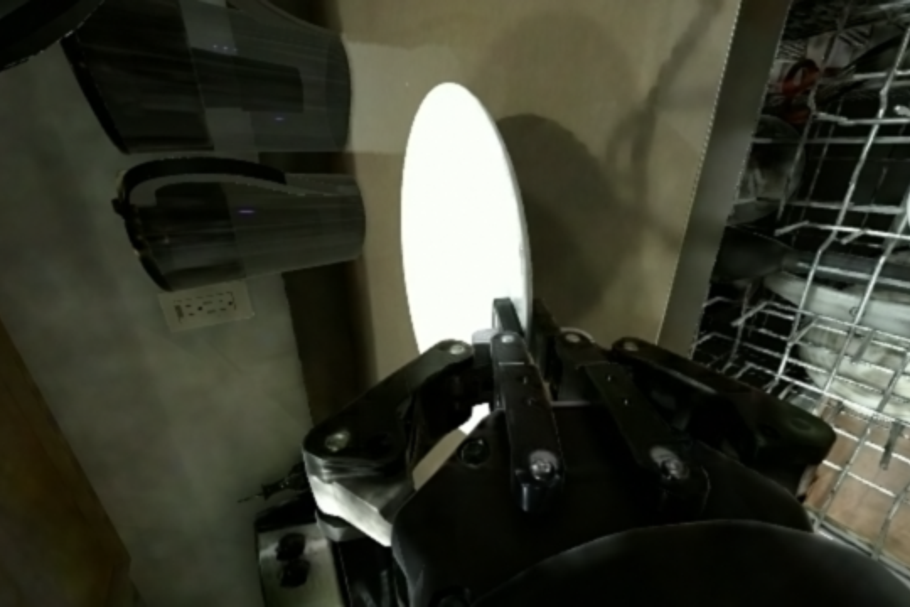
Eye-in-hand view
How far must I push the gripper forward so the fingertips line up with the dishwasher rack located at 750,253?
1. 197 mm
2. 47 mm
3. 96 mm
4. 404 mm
1
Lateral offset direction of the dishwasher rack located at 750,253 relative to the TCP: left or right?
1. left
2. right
2
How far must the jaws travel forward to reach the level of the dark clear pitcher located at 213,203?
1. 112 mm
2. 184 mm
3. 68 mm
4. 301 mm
4
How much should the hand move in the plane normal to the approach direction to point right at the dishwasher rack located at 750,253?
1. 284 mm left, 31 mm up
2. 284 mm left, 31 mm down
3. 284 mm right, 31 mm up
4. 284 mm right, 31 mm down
4
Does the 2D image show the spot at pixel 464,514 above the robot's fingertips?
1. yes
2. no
2
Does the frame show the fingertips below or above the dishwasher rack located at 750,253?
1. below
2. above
1
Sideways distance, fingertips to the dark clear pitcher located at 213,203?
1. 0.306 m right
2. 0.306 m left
2
